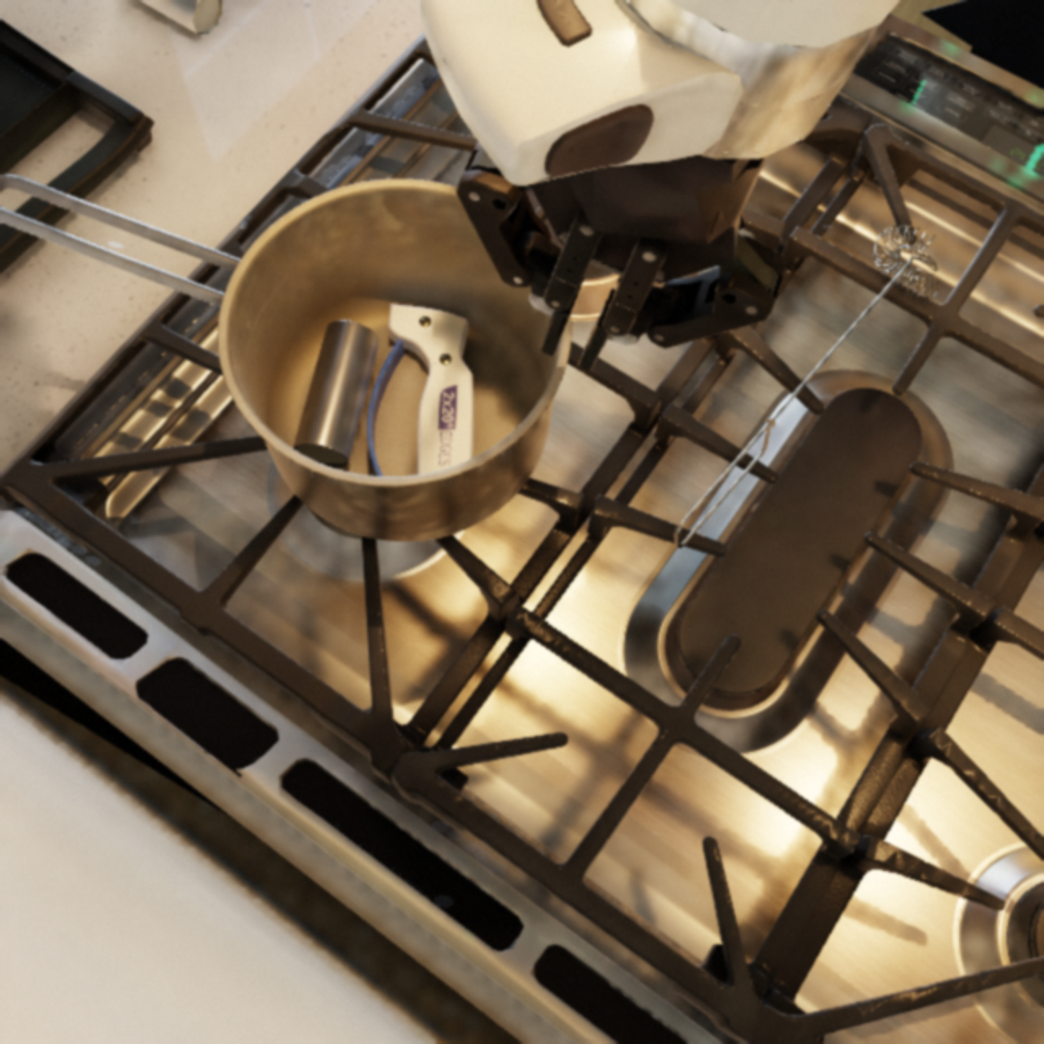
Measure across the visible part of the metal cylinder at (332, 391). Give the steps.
True size ≈ 3.1 cm
Opposite edges: (310, 385), (365, 400)
Size in the image = √((365 − 310)² + (400 − 385)²) = 57 px
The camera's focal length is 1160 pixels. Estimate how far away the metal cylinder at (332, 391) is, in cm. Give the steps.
Distance = focal length × true size / size in the image = 1160 × 3.1 / 57 = 63.1 cm
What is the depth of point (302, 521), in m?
0.711
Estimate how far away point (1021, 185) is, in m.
0.751
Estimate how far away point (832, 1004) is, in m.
0.626
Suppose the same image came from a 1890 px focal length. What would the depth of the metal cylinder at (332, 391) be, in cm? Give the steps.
Distance = focal length × true size / size in the image = 1890 × 3.1 / 57 = 102.8 cm
